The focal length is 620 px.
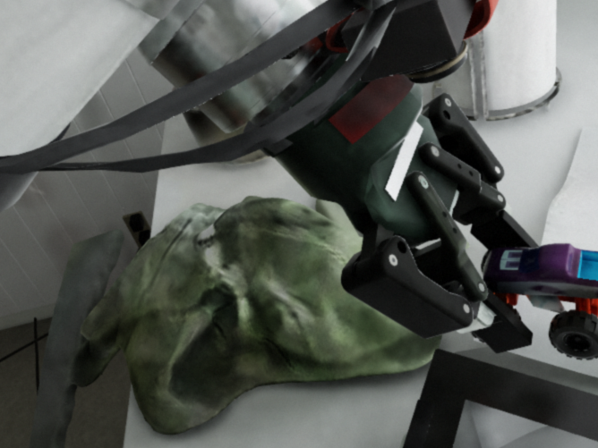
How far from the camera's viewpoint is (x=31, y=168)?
107 millimetres

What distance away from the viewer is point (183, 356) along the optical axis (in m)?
0.490

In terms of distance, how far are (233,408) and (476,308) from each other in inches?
9.41

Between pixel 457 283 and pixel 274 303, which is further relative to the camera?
pixel 274 303

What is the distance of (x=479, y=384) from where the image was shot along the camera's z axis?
375mm

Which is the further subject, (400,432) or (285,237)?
(285,237)

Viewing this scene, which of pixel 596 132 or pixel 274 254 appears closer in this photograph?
pixel 274 254

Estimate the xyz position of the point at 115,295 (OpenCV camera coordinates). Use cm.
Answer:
(-17.0, 6.6, 57.2)

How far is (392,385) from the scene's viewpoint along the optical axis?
1.490 feet

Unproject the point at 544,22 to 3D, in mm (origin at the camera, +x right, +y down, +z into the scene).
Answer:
(236, -194, 603)

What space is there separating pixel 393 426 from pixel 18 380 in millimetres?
1440

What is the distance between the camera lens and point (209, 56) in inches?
9.80

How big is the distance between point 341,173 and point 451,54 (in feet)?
0.293

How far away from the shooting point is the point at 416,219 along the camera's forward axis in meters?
0.291

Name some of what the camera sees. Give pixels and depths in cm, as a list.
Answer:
- green cloth (241,300): 50.5 cm
- toy truck (505,266): 32.5 cm
- paper towel holder (504,117): 64.3 cm

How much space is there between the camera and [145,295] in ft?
1.804

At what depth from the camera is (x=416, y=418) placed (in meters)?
0.361

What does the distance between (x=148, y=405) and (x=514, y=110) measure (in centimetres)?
47.5
